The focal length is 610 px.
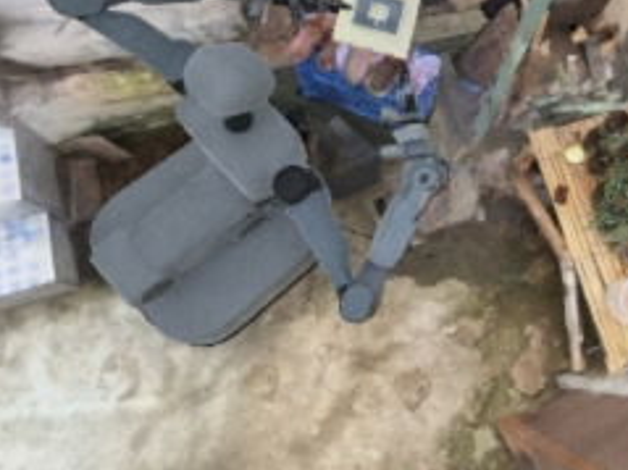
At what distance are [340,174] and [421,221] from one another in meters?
0.36

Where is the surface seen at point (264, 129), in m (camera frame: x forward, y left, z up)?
(1.640, 0.124, 0.269)

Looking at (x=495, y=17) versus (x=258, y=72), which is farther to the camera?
(x=495, y=17)

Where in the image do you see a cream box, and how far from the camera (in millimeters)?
[374, 22], 1581 millimeters

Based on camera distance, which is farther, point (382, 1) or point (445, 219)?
point (445, 219)

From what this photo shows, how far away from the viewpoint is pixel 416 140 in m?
1.54

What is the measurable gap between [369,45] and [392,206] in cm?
43.2

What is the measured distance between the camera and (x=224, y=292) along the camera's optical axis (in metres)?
2.11

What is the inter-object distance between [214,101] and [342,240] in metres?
0.47

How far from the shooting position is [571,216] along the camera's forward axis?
1943 millimetres

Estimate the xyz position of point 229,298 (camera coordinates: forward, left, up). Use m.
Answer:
(2.111, 0.244, -0.190)

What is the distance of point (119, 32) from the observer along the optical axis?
1.58 m

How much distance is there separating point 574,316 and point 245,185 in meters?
1.17

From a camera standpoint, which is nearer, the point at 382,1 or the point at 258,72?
the point at 258,72

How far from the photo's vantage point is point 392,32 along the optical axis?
1.58 metres

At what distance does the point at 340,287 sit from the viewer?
5.382 ft

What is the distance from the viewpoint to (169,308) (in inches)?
83.63

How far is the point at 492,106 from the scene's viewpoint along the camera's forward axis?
6.102 feet
